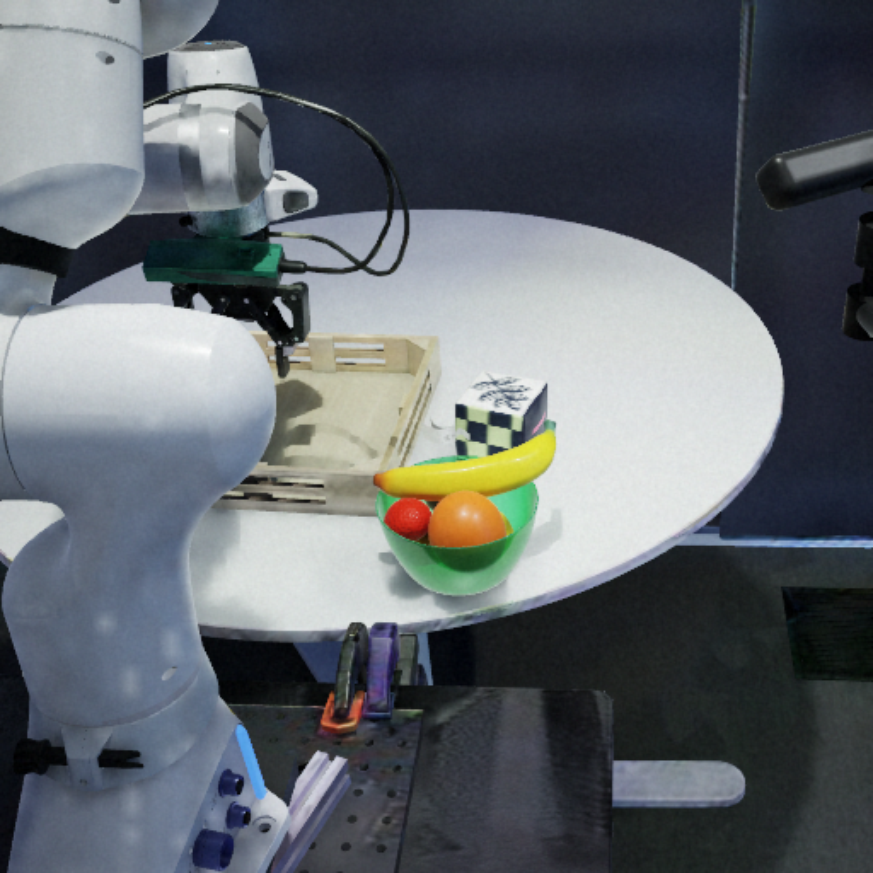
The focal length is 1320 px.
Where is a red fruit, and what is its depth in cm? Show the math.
Pixel: (406, 510)
Endpoints: (390, 504), (427, 529)
Span in pixels = sqrt((427 - 390)^2 + (529 - 504)^2) = 45 px
Real span: about 4.1 cm
Depth = focal length * real span / span in pixels = 1320 * 4.1 / 45 = 120.3 cm
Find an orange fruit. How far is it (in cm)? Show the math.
Pixel: (468, 515)
Endpoints: (429, 519), (502, 519)
Span in pixels = 502 - 429 = 73 px
Real span: about 6.6 cm
Depth = focal length * real span / span in pixels = 1320 * 6.6 / 73 = 119.3 cm
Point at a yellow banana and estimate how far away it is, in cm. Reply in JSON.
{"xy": [502, 474], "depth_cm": 121.2}
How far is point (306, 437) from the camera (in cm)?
148.8
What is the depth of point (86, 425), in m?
0.680
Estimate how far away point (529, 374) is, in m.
1.586
